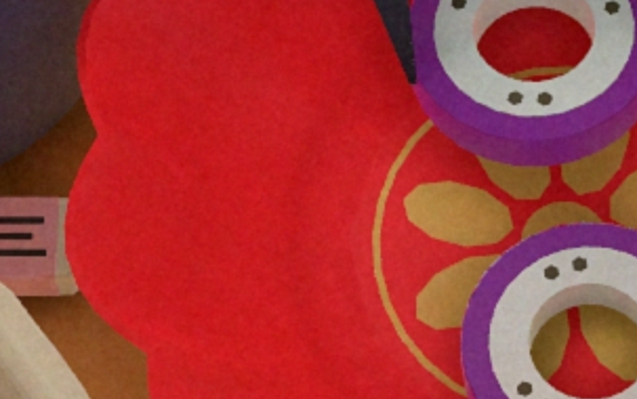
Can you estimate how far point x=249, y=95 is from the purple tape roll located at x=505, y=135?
5.6 centimeters
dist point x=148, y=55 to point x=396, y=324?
7.7 centimeters
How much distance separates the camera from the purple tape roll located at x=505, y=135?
80.7 centimeters
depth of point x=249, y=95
82.6 centimeters
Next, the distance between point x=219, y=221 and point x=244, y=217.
0.7 centimeters
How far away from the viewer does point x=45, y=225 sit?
82.7 centimeters
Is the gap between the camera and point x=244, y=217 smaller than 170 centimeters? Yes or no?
yes
